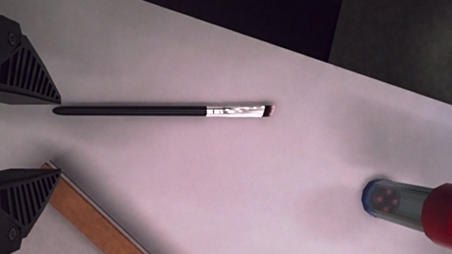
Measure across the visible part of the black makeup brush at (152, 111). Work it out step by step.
Actual size ≈ 14.9 cm
Endpoints: (52, 111), (273, 111)
Size in the image = 273 − 52 = 221 px
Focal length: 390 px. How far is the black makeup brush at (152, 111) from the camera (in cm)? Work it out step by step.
Depth = focal length × actual size / size in the image = 390 × 14.9 / 221 = 26.3 cm
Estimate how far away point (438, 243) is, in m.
0.236
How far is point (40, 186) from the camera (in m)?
0.179
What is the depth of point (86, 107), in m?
0.249
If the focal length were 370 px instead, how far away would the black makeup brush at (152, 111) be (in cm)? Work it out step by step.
Depth = focal length × actual size / size in the image = 370 × 14.9 / 221 = 24.9 cm
